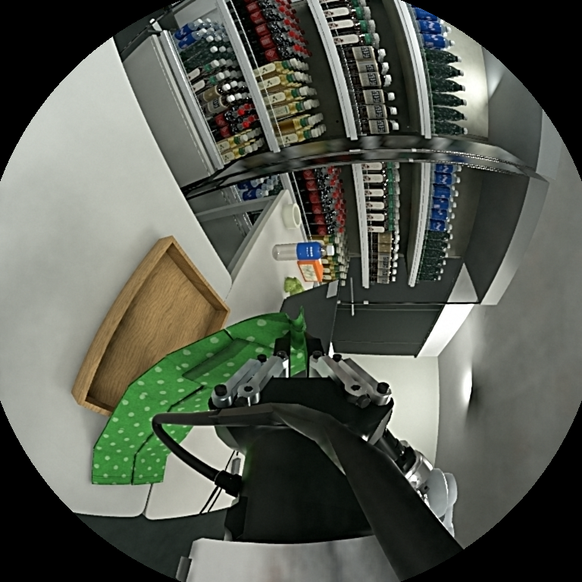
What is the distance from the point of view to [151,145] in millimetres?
256

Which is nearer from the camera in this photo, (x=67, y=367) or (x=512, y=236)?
(x=67, y=367)

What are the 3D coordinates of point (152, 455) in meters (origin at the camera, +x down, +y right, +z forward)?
(0.286, -0.241, 0.240)

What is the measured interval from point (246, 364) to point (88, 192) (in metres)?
0.311

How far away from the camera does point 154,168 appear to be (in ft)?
0.908

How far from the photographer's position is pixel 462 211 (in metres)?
1.052

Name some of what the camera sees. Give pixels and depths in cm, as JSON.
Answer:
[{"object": "white tape roll", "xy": [287, 212], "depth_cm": 79.5}, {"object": "clear water bottle", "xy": [286, 250], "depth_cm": 70.6}]

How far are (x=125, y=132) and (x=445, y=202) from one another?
1231mm

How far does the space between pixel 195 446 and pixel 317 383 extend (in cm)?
44.5

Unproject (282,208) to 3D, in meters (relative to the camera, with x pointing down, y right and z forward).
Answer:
(-0.326, -0.035, 0.806)

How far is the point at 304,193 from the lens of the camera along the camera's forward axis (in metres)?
1.002

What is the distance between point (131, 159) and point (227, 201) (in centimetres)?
87.0

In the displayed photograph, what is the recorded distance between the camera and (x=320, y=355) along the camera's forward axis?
13.4cm

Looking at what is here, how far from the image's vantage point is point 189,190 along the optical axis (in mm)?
932

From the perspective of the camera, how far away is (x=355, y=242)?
1531 mm

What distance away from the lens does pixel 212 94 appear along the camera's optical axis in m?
0.605

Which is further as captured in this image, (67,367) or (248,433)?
(67,367)

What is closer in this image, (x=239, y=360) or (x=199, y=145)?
(x=239, y=360)
